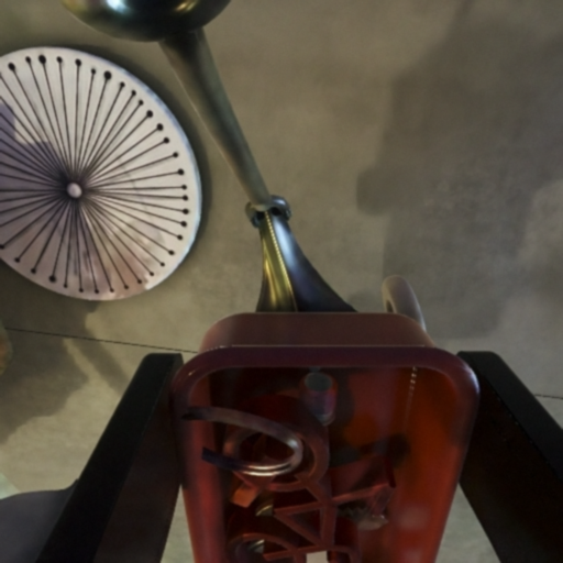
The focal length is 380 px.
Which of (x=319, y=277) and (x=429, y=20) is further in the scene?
(x=429, y=20)

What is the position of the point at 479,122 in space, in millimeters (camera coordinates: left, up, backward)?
(-80, 64, -153)

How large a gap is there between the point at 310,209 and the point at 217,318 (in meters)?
0.072

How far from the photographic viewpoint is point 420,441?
7.7 cm

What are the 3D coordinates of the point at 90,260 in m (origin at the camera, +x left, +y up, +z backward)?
(0.086, 0.010, -0.172)

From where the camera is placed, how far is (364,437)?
0.086 meters

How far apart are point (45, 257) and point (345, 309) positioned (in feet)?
0.504

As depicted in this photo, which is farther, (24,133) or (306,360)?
(24,133)

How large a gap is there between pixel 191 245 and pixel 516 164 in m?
0.144

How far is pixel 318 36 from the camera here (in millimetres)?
143

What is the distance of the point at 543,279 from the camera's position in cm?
17.9

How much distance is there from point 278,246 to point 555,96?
147 millimetres

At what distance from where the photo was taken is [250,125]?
0.511 feet

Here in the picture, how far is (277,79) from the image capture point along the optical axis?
149 mm

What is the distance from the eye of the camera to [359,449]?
87mm

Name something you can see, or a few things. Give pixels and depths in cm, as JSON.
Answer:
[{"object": "small red trinket", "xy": [265, 467], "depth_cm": 7.3}, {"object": "white round disc", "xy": [109, 229], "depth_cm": 16.6}]

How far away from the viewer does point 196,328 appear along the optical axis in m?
0.194
